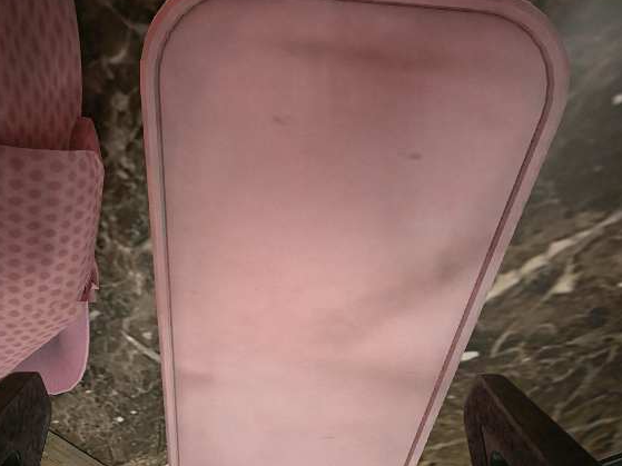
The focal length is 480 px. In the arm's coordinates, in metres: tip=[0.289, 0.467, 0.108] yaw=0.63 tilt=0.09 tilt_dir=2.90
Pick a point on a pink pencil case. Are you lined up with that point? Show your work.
Pink pencil case: at (329, 306)
Going straight down, the gripper lands at: (261, 299)
Offset right in the picture ≈ 0.018 m
Offset up in the picture ≈ -0.001 m
Picture right, in the arm's axes = (cos(yaw), sin(yaw)) = (cos(0.63), sin(0.63)) = (0.808, 0.589)
Picture up, in the arm's axes = (-sin(yaw), cos(yaw)) = (-0.589, 0.808)
Move = offset right · picture right + offset up · picture up = 0.018 · (0.808, 0.589) + (-0.001) · (-0.589, 0.808) = (0.015, 0.010) m
New position = tip + move = (0.289, 0.467) + (0.015, 0.010) = (0.304, 0.477) m
Distance to move = √(0.015² + 0.010²) = 0.018 m
Lined up (within 0.02 m)? 0.018 < 0.02, so yes
